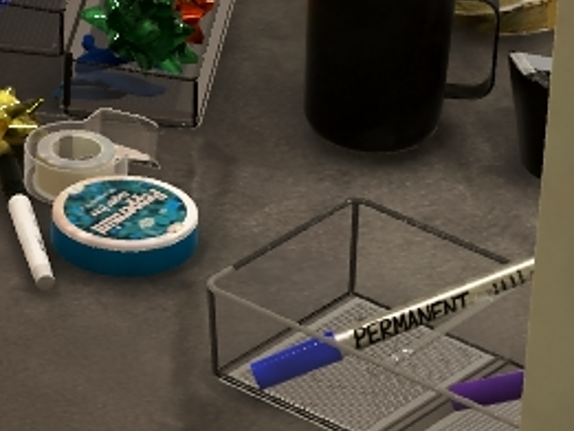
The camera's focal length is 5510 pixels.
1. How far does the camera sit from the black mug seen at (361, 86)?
3.04 m
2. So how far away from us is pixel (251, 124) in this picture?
3.09 m
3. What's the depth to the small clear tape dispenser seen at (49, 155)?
3.00 m
